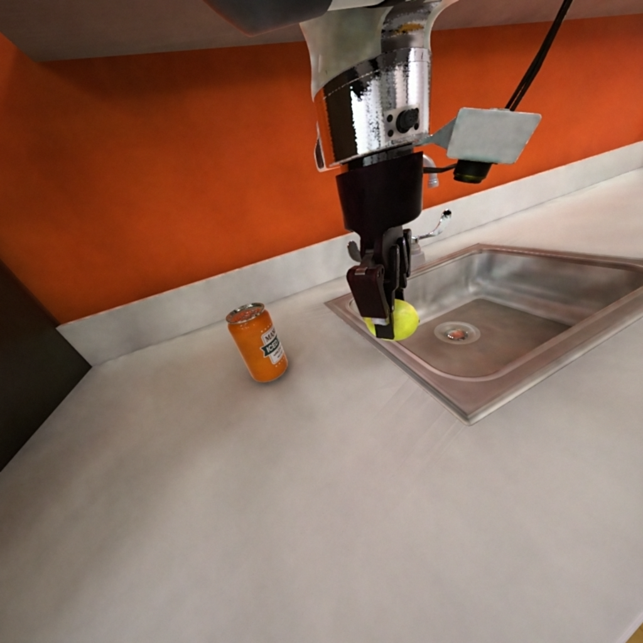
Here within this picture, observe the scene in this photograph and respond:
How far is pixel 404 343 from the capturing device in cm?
51.2

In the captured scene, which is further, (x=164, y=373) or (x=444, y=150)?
(x=444, y=150)

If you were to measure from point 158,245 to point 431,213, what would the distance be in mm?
727

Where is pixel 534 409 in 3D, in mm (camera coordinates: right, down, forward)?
(200, 83, 214)

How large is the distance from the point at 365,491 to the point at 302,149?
2.052 feet

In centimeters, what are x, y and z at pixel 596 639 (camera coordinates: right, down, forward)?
(13.6, 15.7, 11.2)

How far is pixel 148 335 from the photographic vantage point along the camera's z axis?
52.3cm

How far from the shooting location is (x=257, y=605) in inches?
5.79

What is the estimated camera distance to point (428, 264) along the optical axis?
57.7 centimetres

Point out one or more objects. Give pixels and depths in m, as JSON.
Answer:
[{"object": "yellow green lime", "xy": [409, 325], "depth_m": 0.258}, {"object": "orange drink can", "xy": [254, 328], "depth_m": 0.285}]

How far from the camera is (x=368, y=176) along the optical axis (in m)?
0.18

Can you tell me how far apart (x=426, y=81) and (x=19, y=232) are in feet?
2.14

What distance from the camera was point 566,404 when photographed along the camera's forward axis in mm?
212

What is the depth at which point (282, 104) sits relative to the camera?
469 mm

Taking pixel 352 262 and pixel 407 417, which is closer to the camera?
pixel 407 417

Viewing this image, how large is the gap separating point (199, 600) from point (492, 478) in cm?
22.7

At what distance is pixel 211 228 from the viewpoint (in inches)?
19.93

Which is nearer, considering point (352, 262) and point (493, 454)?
point (493, 454)
